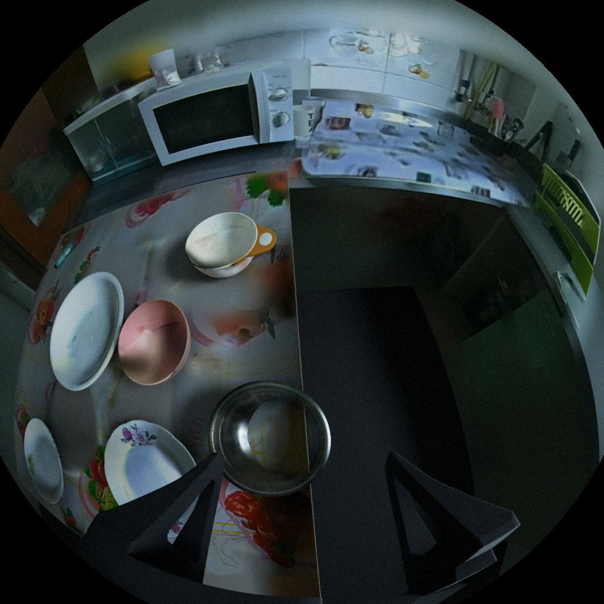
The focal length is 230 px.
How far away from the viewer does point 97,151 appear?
45.7cm

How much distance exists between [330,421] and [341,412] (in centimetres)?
6.8

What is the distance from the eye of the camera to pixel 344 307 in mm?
1193

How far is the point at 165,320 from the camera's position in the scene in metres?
0.28

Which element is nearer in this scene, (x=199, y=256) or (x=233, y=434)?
(x=233, y=434)

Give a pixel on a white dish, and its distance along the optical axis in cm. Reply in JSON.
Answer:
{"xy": [75, 324], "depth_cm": 28.5}

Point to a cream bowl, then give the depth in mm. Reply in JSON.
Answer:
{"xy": [235, 247], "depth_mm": 353}

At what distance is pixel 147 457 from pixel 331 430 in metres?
0.87

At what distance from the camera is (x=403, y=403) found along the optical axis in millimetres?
965

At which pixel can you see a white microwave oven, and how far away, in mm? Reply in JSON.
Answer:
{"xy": [214, 113], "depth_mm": 420}

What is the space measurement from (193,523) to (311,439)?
17.2 centimetres

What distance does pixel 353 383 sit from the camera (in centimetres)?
101.9

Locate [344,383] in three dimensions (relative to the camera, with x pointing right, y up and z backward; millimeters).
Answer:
(195, -374, -1020)

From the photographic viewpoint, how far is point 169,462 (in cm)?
20.9

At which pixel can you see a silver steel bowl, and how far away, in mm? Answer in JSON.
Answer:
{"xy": [232, 437], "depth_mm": 221}

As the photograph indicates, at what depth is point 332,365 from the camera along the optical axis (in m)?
1.06

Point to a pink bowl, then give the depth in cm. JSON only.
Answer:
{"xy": [153, 358], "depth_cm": 26.5}

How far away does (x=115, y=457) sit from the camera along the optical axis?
0.631 feet

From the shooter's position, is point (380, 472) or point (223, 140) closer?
point (223, 140)

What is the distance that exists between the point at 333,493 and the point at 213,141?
4.496ft

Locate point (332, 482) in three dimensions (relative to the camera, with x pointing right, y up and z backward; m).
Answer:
(0.137, -0.797, -0.811)

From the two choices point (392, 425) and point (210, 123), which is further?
point (392, 425)
